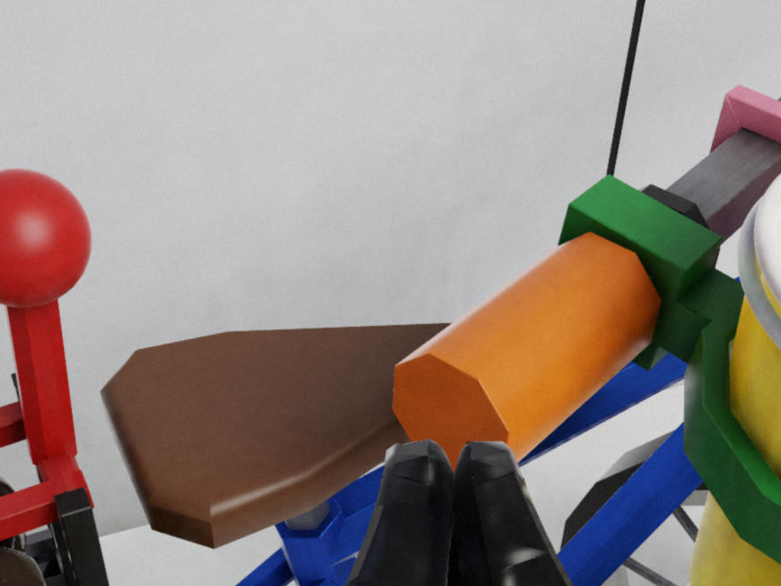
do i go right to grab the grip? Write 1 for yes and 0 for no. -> 1
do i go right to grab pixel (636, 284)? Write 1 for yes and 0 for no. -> 1
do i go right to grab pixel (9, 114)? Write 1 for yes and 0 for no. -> 0
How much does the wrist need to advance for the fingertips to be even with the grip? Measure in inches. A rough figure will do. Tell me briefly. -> Along the tool axis, the grip sits beyond the tool tip by 3 inches.
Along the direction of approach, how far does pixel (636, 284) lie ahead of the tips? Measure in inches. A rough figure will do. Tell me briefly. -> For the fingertips to be even with pixel (636, 284), the arm must advance 3 inches.
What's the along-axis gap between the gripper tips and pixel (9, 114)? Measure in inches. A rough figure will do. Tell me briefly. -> For the fingertips to be even with pixel (9, 114), the arm must advance 11 inches.
